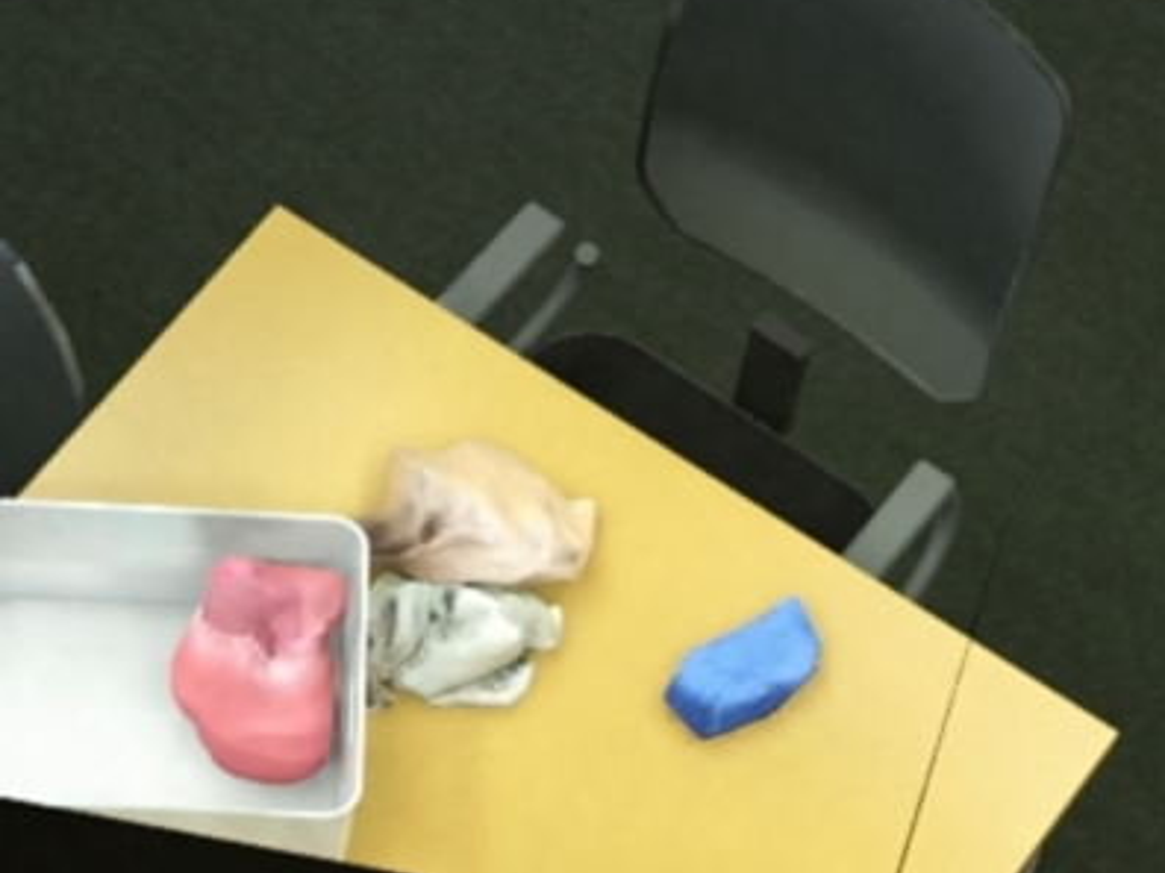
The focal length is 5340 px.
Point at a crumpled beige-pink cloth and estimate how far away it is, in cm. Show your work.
Position in the image: (457, 501)
Edges: (374, 509), (593, 518)
Apparent size = sqrt((593 - 374)**2 + (518 - 509)**2) = 219 px
Actual size ~ 19.6 cm
Distance from the camera = focal length * actual size / apparent size = 5340 * 19.6 / 219 = 477.9 cm
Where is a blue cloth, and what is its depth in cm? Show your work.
Position in the image: (745, 659)
Edges: (673, 713), (817, 636)
Apparent size = sqrt((817 - 673)**2 + (713 - 636)**2) = 163 px
Actual size ~ 15.0 cm
Distance from the camera = focal length * actual size / apparent size = 5340 * 15.0 / 163 = 491.4 cm
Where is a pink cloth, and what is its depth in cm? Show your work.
Position in the image: (275, 665)
Edges: (241, 778), (268, 564)
Apparent size = sqrt((268 - 241)**2 + (778 - 564)**2) = 216 px
Actual size ~ 19.3 cm
Distance from the camera = focal length * actual size / apparent size = 5340 * 19.3 / 216 = 477.1 cm
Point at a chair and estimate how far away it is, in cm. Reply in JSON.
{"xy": [904, 174], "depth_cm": 503.2}
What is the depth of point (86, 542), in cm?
455.7
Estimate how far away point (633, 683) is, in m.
4.707
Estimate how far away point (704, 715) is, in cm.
469.0
